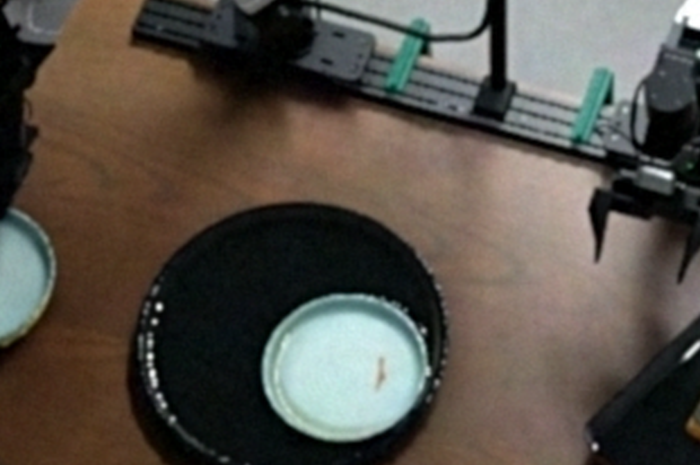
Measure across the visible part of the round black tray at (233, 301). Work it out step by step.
Physical span ~ 35.5 cm
Opposite edges: (136, 340), (448, 340)
Apparent span = 448 - 136 = 312 px
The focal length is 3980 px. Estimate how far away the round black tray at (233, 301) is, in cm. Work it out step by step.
Depth = focal length * physical span / apparent span = 3980 * 35.5 / 312 = 452.9 cm
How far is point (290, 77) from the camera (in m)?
4.734
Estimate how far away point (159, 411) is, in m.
4.446
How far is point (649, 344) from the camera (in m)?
4.505
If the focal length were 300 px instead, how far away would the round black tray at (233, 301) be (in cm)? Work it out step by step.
Depth = focal length * physical span / apparent span = 300 * 35.5 / 312 = 34.1 cm
